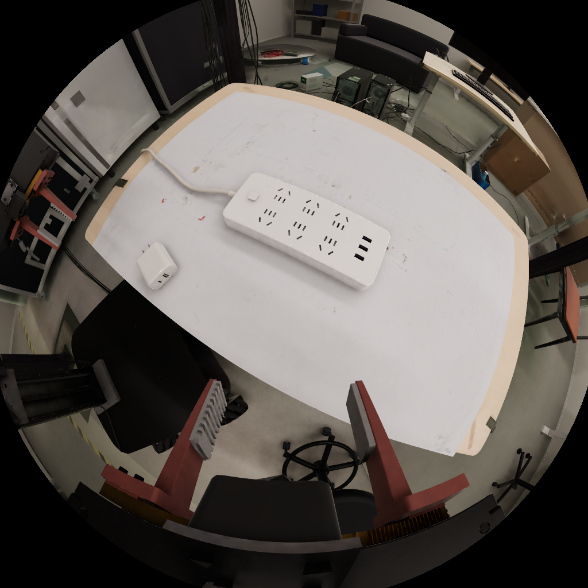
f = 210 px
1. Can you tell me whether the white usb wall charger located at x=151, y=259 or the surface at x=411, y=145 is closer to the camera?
The white usb wall charger located at x=151, y=259
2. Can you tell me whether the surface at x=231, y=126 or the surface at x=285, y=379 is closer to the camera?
The surface at x=285, y=379
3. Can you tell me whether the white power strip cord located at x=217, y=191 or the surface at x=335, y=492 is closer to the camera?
The white power strip cord located at x=217, y=191
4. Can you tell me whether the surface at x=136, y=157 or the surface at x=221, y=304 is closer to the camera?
The surface at x=221, y=304
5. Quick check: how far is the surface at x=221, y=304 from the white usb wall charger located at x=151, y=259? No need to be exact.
Roughly 5 inches
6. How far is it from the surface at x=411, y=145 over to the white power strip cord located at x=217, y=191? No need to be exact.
Roughly 17 inches
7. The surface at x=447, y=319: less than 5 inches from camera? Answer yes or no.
No
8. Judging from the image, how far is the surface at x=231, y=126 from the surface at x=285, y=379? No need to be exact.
Roughly 18 inches
